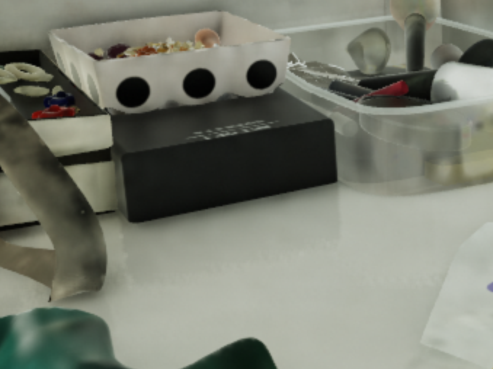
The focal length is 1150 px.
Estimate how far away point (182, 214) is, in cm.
56.4
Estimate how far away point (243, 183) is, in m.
0.57
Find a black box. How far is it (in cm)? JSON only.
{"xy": [265, 134], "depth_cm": 57.3}
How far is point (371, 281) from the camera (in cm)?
47.9
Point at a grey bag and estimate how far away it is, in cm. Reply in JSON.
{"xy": [39, 182], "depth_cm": 48.3}
